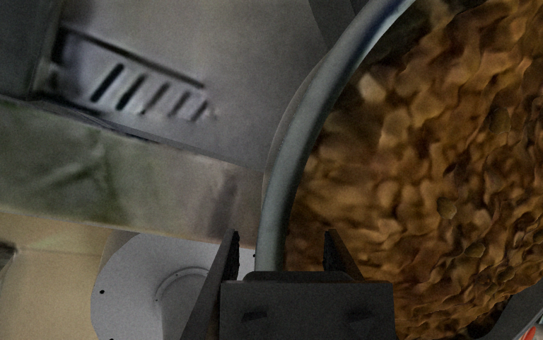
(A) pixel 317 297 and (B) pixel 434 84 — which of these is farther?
(B) pixel 434 84

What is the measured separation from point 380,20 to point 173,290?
827 mm

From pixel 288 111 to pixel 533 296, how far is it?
0.34 meters

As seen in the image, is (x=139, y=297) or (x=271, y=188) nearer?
(x=271, y=188)

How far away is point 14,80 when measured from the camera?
19.0 cm

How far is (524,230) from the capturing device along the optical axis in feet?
0.72

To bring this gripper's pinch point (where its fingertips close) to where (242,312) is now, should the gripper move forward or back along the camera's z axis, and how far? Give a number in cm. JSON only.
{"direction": "back", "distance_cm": 11.4}

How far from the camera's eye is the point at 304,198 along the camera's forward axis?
17.8 centimetres

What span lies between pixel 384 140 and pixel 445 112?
0.04 m

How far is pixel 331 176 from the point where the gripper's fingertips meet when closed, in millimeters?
52

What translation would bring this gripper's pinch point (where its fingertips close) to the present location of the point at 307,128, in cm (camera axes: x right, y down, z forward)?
(1.1, -6.3, -2.5)

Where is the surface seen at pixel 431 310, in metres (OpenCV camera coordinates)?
(0.123, 0.108, 0.217)

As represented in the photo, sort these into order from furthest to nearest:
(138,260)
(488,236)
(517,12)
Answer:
(138,260) → (488,236) → (517,12)

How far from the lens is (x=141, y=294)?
0.80m

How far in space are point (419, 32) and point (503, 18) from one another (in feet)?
0.18

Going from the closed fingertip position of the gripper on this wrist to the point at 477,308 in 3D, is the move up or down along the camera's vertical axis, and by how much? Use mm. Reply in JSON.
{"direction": "down", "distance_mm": 74}

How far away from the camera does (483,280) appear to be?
0.22 meters

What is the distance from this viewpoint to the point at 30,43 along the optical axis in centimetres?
18.9

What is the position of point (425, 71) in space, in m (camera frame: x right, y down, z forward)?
(0.085, -0.054, 0.155)

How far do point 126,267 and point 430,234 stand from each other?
79.6 cm

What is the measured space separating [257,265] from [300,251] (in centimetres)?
4.9

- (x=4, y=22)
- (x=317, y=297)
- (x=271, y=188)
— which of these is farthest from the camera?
(x=4, y=22)

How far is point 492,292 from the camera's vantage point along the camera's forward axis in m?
0.23

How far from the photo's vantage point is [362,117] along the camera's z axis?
0.16m

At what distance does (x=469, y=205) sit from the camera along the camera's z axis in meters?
0.19

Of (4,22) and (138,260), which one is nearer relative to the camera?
(4,22)

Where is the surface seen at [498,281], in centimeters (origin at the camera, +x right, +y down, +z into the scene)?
(19.0, 9.3, 23.6)
